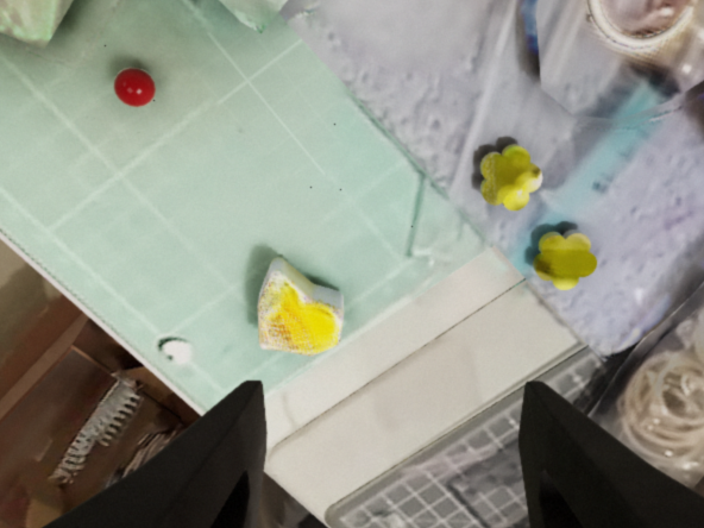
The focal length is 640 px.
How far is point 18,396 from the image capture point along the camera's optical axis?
95.6 centimetres

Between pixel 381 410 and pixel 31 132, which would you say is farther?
pixel 381 410

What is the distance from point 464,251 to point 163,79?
0.352 feet

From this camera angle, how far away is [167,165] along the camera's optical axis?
0.195 m

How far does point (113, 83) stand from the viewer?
0.601 feet

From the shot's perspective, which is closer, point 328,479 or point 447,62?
point 447,62

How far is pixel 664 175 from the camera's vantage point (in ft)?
0.654

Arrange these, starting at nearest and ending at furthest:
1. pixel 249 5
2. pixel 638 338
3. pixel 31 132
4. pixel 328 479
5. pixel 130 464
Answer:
pixel 249 5, pixel 31 132, pixel 638 338, pixel 328 479, pixel 130 464

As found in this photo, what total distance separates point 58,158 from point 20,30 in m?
0.039

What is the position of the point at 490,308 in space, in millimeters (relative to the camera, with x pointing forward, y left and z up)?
(224, -50, -16)

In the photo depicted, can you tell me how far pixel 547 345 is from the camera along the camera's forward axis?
0.761ft

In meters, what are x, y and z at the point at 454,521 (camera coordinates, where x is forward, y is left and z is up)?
(0.270, -0.044, -0.107)

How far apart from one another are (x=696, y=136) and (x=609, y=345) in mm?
81

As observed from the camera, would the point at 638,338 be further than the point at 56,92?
Yes

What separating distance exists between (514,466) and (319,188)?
0.142m

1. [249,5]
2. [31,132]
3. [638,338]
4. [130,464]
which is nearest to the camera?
[249,5]

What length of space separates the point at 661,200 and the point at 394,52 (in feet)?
0.336

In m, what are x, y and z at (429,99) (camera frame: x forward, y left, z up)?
(0.186, -0.023, 0.049)

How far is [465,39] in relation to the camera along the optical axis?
0.584 feet

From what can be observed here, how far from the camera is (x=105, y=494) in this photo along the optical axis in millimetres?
72

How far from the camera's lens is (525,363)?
0.235 metres

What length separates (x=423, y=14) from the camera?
17.5cm

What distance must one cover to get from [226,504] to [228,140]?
0.388 feet
